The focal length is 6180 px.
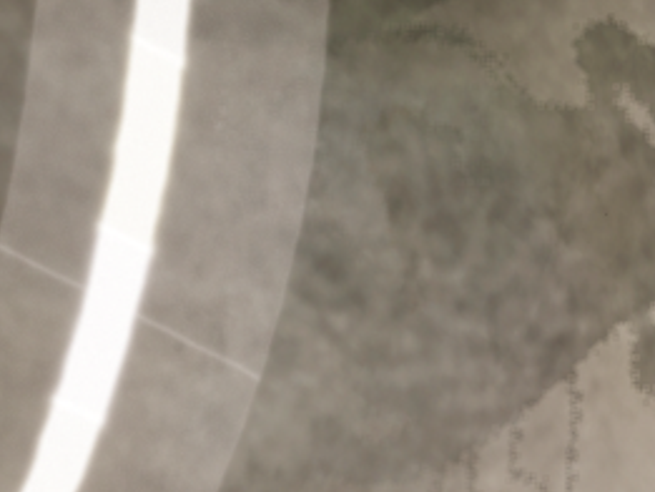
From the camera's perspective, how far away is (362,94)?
553mm

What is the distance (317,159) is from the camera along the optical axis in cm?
54.9

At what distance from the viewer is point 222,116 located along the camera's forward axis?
0.54 metres

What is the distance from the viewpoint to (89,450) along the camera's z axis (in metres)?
0.54

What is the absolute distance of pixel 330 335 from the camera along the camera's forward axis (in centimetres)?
54.7

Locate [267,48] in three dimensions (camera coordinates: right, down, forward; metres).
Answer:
(-0.005, -0.017, 0.548)

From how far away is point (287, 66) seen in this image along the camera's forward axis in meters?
0.55

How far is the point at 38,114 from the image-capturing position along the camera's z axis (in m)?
0.54

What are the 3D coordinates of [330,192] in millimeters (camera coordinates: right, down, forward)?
(0, -5, 549)

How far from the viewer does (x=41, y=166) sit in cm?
53.5

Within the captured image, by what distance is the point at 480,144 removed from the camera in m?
0.56

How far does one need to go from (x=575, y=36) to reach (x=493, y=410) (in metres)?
0.04

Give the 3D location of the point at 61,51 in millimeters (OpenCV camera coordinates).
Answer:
(-23, -17, 538)
